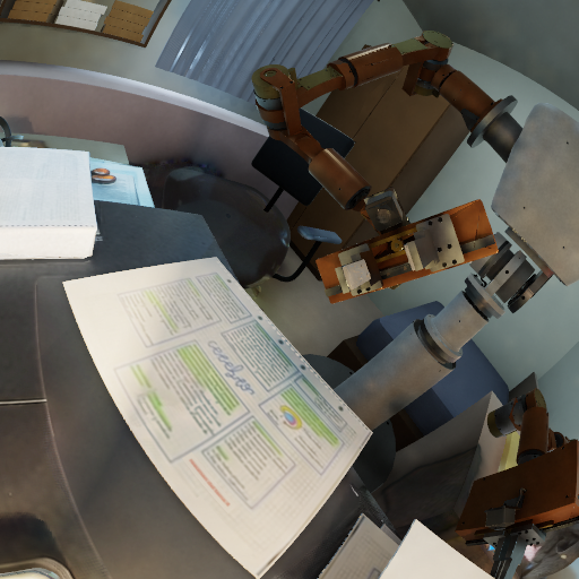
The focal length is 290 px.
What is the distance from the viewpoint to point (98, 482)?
0.13 m

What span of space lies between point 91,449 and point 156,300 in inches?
6.45

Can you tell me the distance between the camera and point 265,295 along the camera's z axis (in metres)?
1.76

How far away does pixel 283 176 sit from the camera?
1.42 meters

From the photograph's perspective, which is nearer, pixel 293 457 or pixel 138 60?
pixel 293 457

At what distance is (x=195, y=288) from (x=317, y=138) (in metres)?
1.27

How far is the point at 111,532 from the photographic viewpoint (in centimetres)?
11.3

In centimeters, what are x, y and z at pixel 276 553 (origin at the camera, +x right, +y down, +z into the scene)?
(-1.0, 19.5, 15.2)

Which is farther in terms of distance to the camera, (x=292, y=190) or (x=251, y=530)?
(x=292, y=190)

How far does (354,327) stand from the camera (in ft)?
6.72

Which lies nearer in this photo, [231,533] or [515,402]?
[231,533]

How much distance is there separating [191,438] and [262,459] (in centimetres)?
6.2

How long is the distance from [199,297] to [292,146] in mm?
328

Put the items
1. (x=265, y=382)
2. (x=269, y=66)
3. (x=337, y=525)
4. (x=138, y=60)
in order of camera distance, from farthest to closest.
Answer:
(x=138, y=60)
(x=269, y=66)
(x=265, y=382)
(x=337, y=525)

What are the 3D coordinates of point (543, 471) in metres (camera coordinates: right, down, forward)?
(0.271, 0.194, 0.182)

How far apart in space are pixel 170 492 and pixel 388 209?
262mm

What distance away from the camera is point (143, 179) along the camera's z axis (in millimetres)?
795

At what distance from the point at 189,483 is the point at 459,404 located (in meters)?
1.29

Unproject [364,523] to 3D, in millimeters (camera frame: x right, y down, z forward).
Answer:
(68, 212, 199)

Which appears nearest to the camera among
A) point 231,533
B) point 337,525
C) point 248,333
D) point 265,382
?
point 231,533

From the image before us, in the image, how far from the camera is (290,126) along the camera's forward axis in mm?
435

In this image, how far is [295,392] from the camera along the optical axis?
28.8cm

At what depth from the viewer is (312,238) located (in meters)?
1.05
